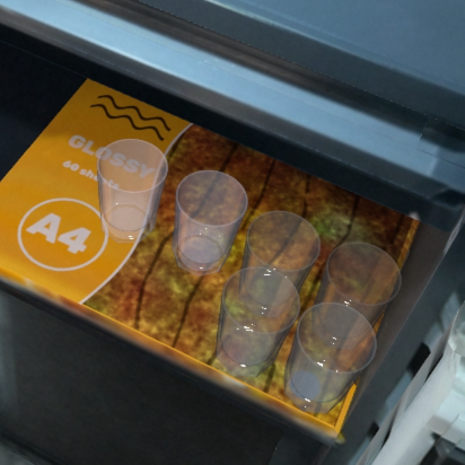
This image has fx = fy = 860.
Please, the length of the small clear glass at pixel (203, 234)?
Answer: 79 mm
I need the width of the small clear glass at pixel (203, 234).
Answer: 47 mm
Where along the depth axis is the clear glass at pixel (269, 233), counting from the camera?
Answer: 616 mm
So how far away from us is the small clear glass at pixel (203, 234) in this picture?
Answer: 596 mm
